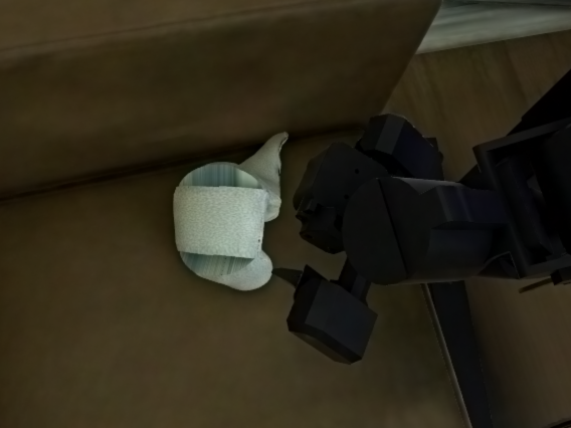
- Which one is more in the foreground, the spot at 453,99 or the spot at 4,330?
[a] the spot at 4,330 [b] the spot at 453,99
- [a] the spot at 4,330
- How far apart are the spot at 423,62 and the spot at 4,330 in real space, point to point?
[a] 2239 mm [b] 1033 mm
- [b] 1033 mm
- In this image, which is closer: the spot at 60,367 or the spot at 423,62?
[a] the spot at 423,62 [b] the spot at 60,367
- [b] the spot at 60,367
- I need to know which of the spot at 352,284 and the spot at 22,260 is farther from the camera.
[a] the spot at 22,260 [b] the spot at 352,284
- [a] the spot at 22,260
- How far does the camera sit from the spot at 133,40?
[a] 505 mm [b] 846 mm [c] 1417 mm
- [a] 505 mm
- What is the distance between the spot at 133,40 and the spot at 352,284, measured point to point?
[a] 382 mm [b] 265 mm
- [b] 265 mm
